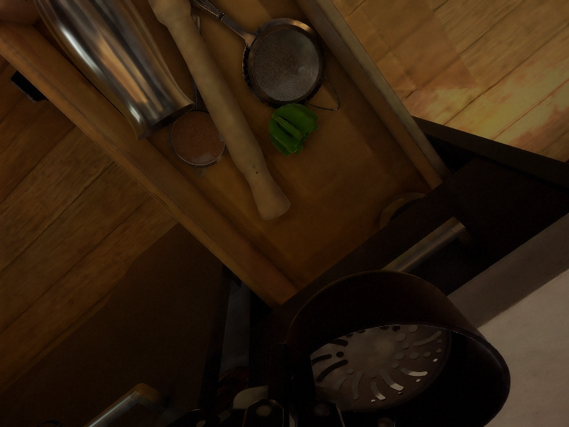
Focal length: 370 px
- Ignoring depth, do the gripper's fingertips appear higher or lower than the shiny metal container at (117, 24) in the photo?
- lower
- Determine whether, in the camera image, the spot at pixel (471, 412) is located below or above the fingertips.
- below
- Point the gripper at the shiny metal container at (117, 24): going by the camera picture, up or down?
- up
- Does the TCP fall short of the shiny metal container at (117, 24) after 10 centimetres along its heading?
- yes
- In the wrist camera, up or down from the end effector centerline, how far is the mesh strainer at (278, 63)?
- up 17.5 centimetres
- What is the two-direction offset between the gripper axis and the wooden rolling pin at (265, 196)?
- left 2.6 centimetres, then up 2.6 centimetres
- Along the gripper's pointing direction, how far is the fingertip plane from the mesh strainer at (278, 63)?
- 27.1 centimetres
